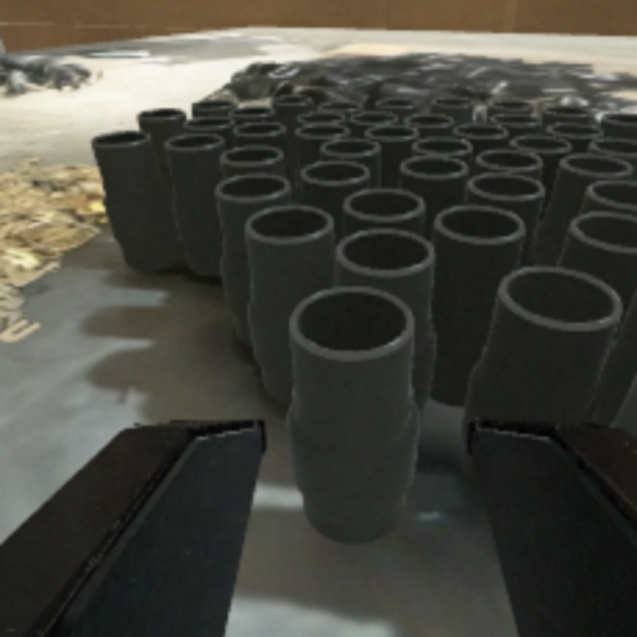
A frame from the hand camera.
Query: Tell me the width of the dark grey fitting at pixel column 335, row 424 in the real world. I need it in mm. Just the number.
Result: 25
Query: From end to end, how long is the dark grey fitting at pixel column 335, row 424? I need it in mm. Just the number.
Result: 52
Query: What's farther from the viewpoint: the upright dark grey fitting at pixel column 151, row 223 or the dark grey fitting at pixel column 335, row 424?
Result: upright dark grey fitting
